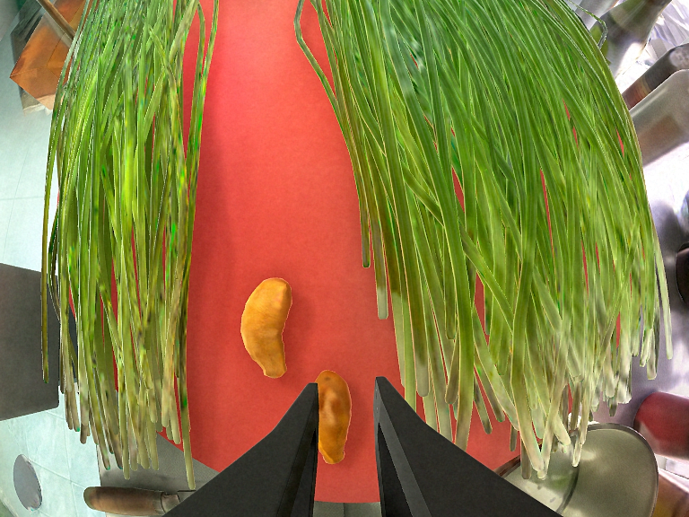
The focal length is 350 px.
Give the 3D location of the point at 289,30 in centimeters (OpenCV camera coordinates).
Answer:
(-3.7, -15.5, 20.2)

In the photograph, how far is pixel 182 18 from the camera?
0.18 metres

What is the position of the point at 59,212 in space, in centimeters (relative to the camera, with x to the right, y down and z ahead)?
(-15.8, -2.6, 15.0)

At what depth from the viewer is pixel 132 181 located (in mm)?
153

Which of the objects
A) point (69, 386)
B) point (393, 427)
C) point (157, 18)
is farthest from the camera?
point (157, 18)

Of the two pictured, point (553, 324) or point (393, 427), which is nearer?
point (393, 427)

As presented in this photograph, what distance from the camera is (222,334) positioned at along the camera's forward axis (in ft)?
0.56

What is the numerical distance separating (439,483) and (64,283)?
19.4cm

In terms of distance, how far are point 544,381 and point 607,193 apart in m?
0.10

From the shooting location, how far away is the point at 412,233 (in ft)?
0.46

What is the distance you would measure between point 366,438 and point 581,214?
158mm

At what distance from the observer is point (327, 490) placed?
0.16 m

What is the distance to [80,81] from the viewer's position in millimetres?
164

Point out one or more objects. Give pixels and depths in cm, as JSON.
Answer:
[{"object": "green onion", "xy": [420, 351], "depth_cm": 13.5}]

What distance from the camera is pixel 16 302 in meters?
0.25

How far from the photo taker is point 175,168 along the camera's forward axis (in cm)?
16.0

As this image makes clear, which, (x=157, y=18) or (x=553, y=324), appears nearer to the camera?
(x=553, y=324)

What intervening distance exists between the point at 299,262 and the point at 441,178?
0.08 metres
